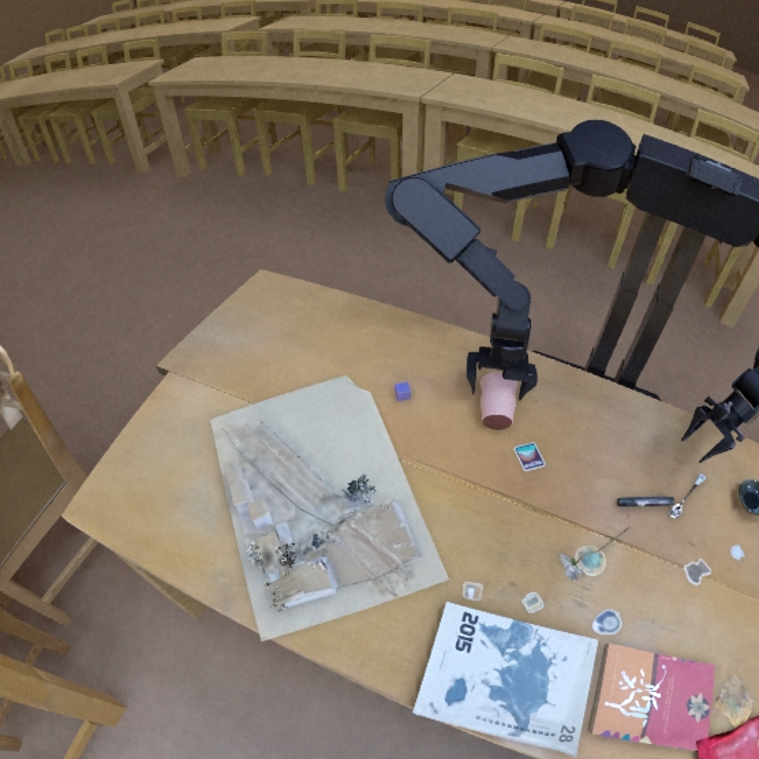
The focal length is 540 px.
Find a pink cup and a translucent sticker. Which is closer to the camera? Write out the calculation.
Pink cup: at (501, 397), depth ~ 108.9 cm
Translucent sticker: at (736, 696), depth ~ 82.3 cm
Depths: 82.3 < 108.9
Answer: translucent sticker
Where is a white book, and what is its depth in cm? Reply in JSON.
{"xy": [537, 669], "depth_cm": 84.3}
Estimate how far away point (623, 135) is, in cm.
81.0
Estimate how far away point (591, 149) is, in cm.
81.9
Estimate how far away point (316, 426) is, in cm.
112.7
